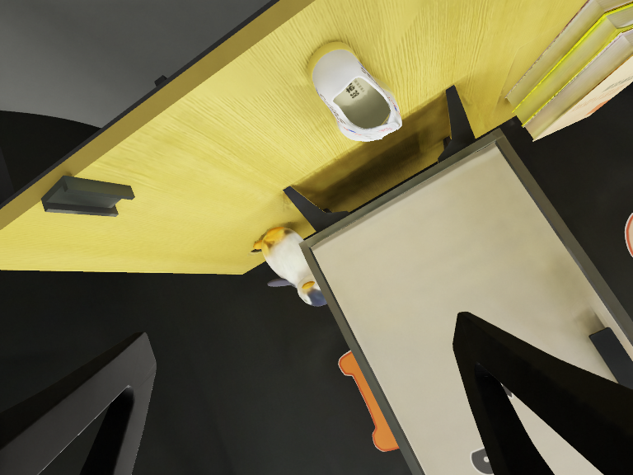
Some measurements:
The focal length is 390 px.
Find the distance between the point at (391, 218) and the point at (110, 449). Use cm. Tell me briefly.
The Euclidean distance from the point at (391, 218) to the point at (110, 449) measures 62.3 cm.
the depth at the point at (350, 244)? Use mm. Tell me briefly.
In camera coordinates, the point at (350, 244) has a depth of 701 mm.
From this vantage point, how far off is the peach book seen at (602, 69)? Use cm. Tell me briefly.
From the lens, the peach book seen at (602, 69) is about 66.8 cm away.
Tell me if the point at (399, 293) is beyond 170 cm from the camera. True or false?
false
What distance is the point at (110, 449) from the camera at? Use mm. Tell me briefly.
The point at (110, 449) sits 94 mm from the camera.
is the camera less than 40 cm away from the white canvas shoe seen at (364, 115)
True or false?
false
